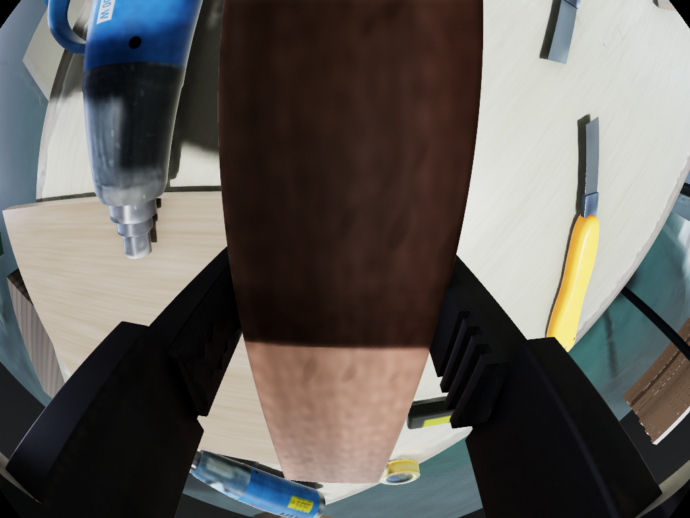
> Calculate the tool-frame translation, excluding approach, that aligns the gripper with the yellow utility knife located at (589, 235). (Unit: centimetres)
right: 19.0, then down: 2.1
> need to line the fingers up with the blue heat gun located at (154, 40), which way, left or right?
left
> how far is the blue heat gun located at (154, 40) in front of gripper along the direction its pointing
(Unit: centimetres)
6.3
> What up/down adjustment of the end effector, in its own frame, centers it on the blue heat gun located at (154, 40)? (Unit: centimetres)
up: 9.0
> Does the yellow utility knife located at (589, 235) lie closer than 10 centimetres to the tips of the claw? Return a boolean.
false
